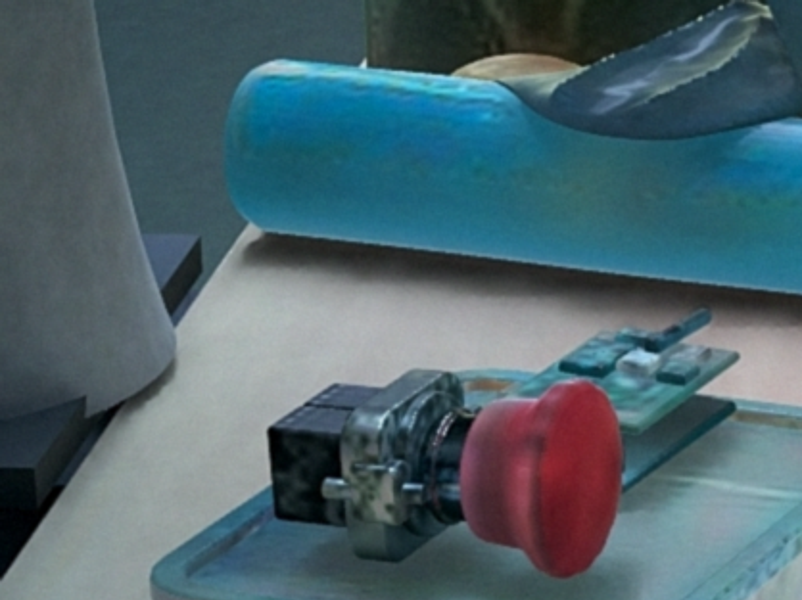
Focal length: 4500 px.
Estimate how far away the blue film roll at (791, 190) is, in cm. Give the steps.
Physical size ≈ 4.4 cm
Endpoints: (779, 291), (800, 118)
Apparent size = √((800 − 779)² + (291 − 118)²) = 174 px
Distance = focal length × physical size / apparent size = 4500 × 4.4 / 174 = 113.8 cm
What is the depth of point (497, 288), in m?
1.159
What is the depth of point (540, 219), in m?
1.150
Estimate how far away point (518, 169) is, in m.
1.149
